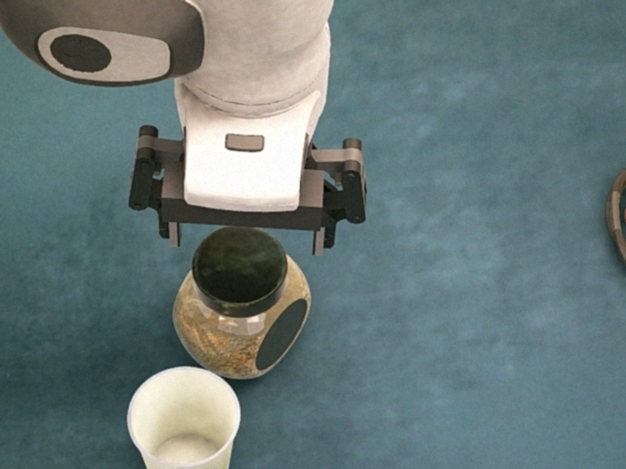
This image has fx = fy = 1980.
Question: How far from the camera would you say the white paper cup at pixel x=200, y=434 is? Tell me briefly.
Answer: 1.36 m, roughly.

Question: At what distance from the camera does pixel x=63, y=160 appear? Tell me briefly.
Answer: Its depth is about 1.50 m.

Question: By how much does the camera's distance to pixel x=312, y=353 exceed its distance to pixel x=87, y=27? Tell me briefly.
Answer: Depth difference is 0.40 m.

